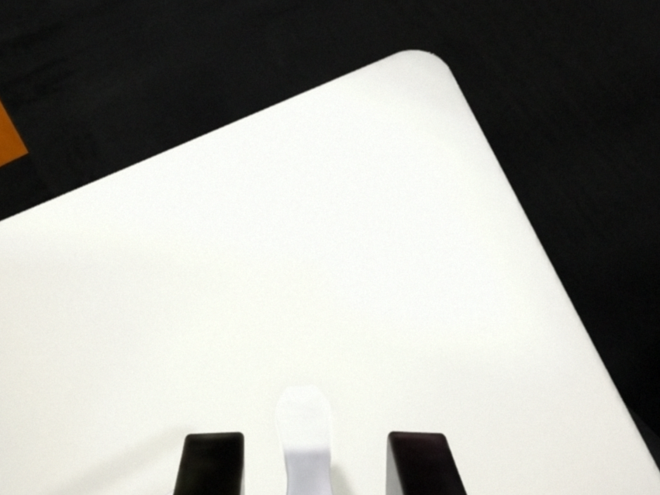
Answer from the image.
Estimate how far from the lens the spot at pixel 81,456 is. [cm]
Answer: About 33.3 cm.
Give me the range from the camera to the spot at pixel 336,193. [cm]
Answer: About 37.4 cm from the camera.
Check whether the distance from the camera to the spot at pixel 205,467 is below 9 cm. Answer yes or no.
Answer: no
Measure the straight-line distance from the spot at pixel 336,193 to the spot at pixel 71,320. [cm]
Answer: Close to 9.5 cm.
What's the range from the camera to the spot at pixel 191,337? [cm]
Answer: Around 35.0 cm.
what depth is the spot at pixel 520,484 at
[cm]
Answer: About 33.2 cm from the camera.
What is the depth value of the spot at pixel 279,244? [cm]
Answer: Around 36.6 cm.
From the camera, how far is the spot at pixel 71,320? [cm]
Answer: Looks like 35.2 cm.
